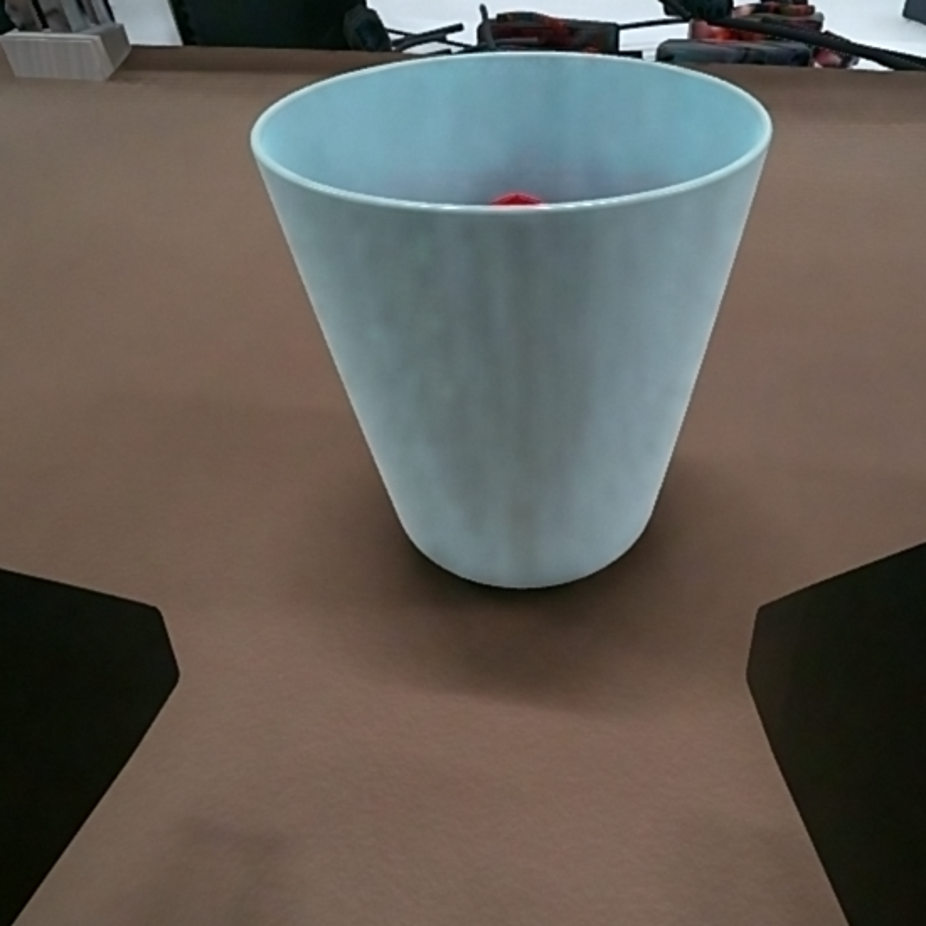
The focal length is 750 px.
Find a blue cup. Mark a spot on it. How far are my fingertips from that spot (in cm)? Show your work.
Where the fingertips would meet: at (460, 638), depth ~ 9.6 cm
Blue cup: at (457, 315), depth ~ 9.7 cm
Forward = object depth - fingertip depth = 9.7 - 9.6 = 0.1 cm
Right of the fingertips ~ -0.1 cm
Down from the fingertips ~ -4.2 cm
Distance = sqrt(forward**2 + right**2 + down**2) = sqrt(0.1**2 + (-0.1)**2 + (-4.2)**2) = 4.2 cm
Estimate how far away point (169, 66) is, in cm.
45.1
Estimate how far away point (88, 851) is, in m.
0.12
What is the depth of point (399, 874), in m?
0.11
